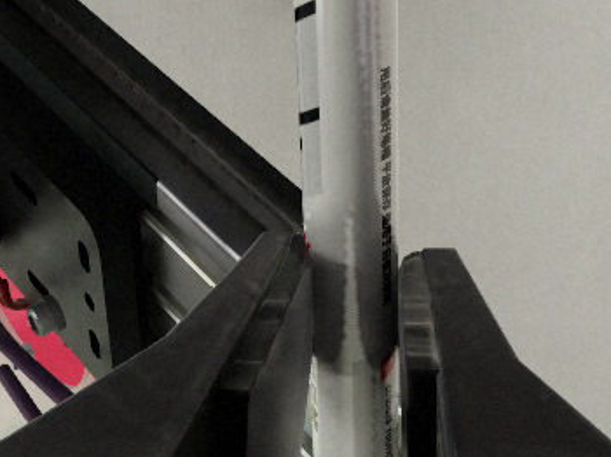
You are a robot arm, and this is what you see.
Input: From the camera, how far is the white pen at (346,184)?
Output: About 0.135 m.
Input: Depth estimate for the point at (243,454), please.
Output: Roughly 0.107 m from the viewpoint.
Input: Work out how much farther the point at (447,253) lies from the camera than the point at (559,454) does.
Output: Looks like 0.055 m.
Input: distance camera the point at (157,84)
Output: 0.394 m from the camera.
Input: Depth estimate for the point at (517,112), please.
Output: The depth is 0.227 m.
